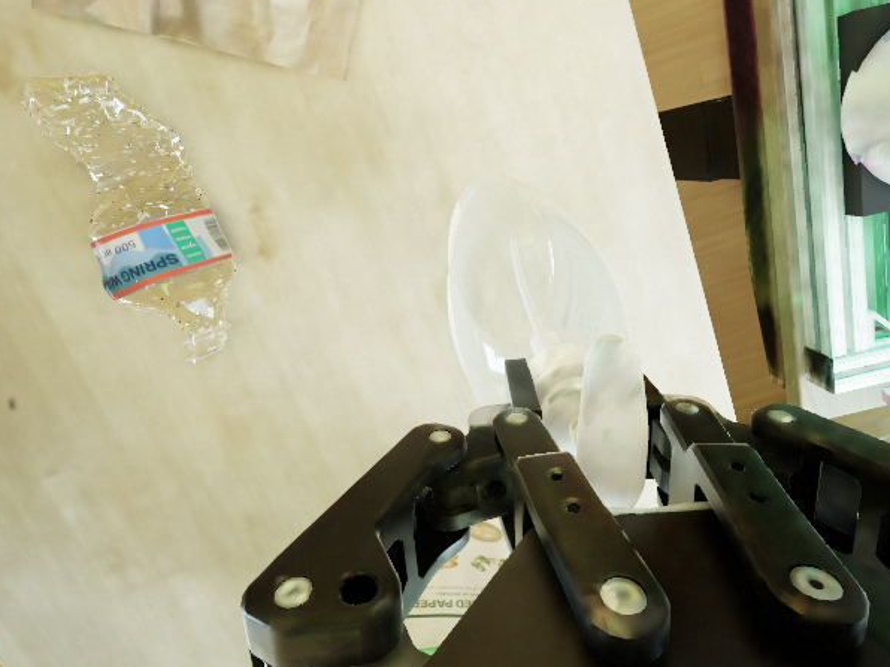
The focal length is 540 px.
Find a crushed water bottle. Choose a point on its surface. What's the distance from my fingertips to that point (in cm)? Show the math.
Where the fingertips would meet: pixel (565, 387), depth ≈ 17.3 cm
Crushed water bottle: pixel (167, 233), depth ≈ 34.2 cm
Ahead = object depth − fingertip depth = 34.2 − 17.3 = 16.9 cm
Right of the fingertips ≈ -21.8 cm
Down from the fingertips ≈ -6.8 cm
Straight-line distance = √(ahead² + right² + down²) = √(16.9² + (-21.8)² + (-6.8)²) = 28.4 cm
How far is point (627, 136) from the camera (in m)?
0.39
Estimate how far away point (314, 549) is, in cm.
8.8
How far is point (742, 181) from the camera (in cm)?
59.8
